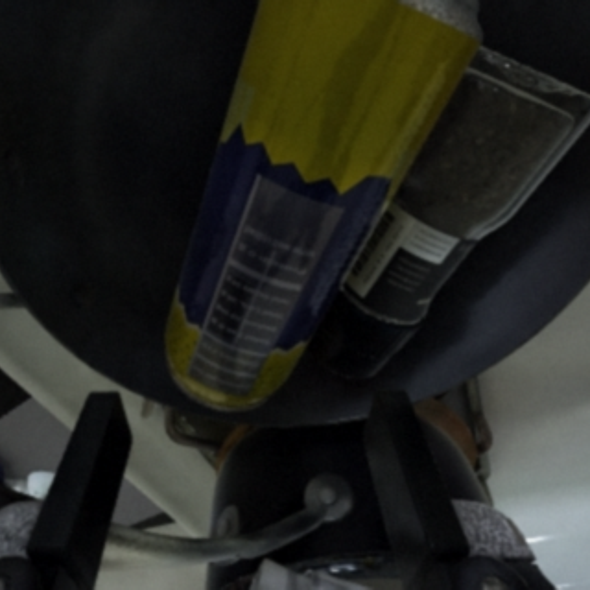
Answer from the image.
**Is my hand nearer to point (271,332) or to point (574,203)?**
Point (271,332) is closer.

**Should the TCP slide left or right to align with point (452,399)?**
From what I can see, right.

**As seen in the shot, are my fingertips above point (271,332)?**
No.

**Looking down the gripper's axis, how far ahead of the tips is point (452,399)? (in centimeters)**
About 13.6 cm.

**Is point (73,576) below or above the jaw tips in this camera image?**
Point (73,576) appears below the jaw tips in the camera image.

